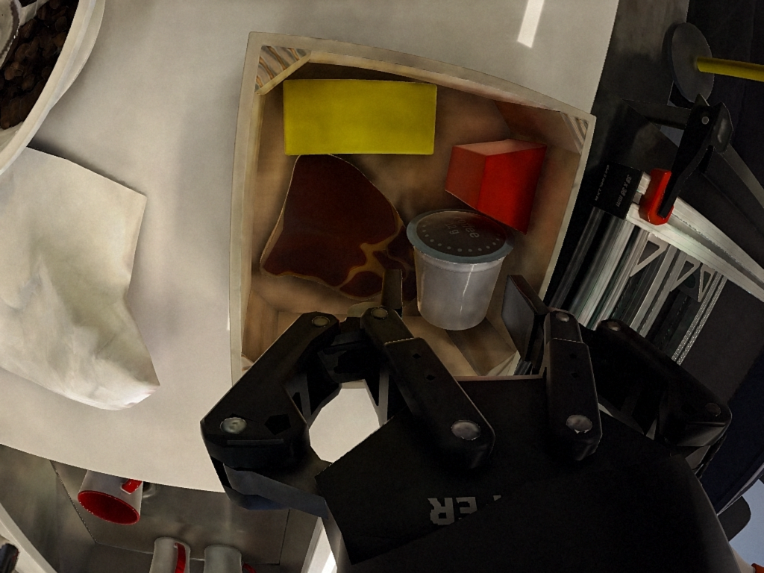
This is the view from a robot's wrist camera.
**Question:** How much distance separates the camera from the red block @ (492, 183)?
a) 477 mm b) 154 mm c) 271 mm
**Answer:** b

**Question:** How distant is pixel (520, 23) from the gripper fingertips?
a) 145 mm b) 235 mm
**Answer:** a

**Question:** remaining gripper advance to pixel (133, 301)?
**Answer:** 5 mm

**Question:** Which gripper-frame move puts the fingers right at pixel (327, 418)?
a) 70 mm left, 115 mm down, 34 mm forward b) 70 mm left, 115 mm up, 34 mm forward c) 70 mm right, 115 mm up, 34 mm forward d) 70 mm right, 115 mm down, 34 mm forward
**Answer:** a

**Question:** The red block @ (492, 183) — how much sideways and how much up or down to line up?
a) 15 mm right, 47 mm down b) 15 mm right, 47 mm up
**Answer:** b

